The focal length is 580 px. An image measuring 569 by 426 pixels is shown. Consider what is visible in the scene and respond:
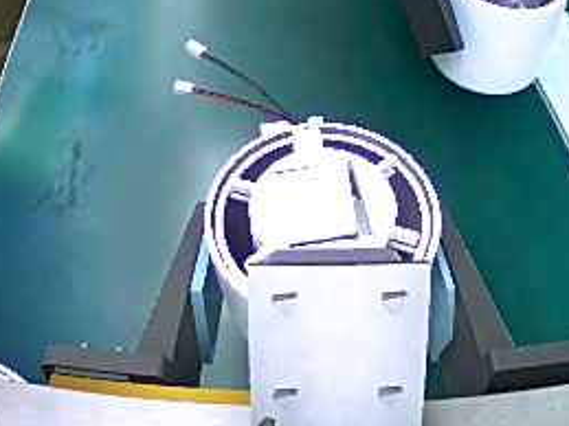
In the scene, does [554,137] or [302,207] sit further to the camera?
[554,137]

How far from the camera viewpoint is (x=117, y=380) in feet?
0.367

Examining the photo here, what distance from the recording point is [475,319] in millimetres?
128

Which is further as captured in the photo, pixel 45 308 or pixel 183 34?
pixel 183 34

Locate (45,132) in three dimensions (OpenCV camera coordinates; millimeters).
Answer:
(-131, -40, 295)

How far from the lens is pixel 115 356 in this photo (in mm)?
116

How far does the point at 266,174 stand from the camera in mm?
153

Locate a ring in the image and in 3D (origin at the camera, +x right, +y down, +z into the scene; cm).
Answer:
(260, 220), at (-0.6, 0.2, 14.5)

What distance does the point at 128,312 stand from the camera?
24.1 cm

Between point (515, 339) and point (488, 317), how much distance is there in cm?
11.5

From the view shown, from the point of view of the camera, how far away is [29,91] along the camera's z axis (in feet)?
1.023

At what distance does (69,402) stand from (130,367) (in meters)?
0.016

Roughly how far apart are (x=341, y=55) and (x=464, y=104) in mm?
76

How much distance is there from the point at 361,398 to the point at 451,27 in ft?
0.592

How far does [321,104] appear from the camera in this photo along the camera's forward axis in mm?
301

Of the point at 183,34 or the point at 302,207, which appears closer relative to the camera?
the point at 302,207

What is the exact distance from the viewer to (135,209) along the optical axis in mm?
268

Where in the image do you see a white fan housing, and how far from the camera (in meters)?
[504, 45], 0.224 meters

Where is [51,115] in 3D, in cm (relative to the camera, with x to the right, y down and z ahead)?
(-13.1, -5.1, 30.1)
